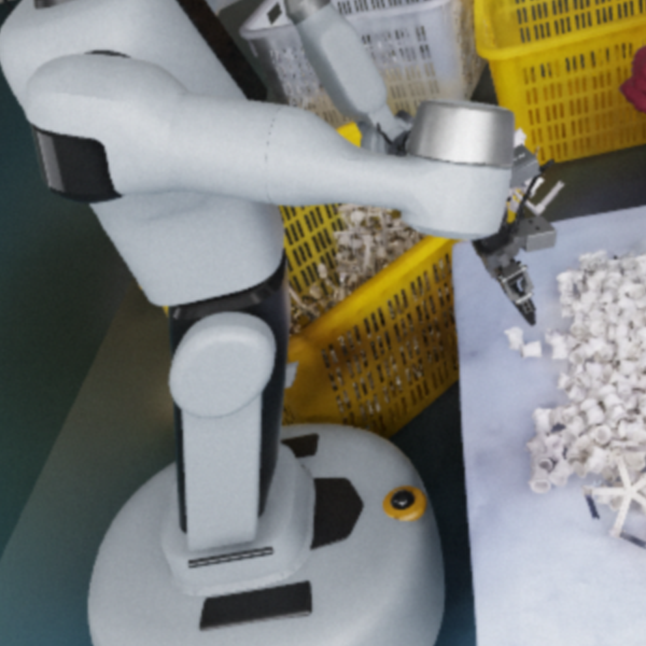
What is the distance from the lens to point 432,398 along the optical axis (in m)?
2.040

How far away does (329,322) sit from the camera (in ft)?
5.602

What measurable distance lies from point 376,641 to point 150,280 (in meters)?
0.632

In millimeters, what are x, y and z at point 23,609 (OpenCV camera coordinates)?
(-626, 598, 1901)

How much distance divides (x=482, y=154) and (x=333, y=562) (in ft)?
2.727

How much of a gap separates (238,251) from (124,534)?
0.714 metres

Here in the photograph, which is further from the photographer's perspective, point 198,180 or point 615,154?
point 615,154

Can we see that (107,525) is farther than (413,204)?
Yes

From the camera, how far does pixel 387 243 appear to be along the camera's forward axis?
7.534 ft

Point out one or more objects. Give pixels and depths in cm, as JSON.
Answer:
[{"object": "yellow basket", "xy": [590, 105], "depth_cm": 255.3}, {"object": "branched rack", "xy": [620, 488], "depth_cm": 112.5}]

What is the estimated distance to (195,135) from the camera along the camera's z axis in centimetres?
82.2

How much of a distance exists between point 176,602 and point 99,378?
3.778ft

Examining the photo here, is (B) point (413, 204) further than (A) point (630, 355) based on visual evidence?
No

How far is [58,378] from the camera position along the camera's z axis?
8.368ft

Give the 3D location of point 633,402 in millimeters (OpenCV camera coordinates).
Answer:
(420, 108, 1252)

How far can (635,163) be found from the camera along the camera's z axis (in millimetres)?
2569

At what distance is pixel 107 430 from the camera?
2.302 m

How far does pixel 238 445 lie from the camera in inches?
50.40
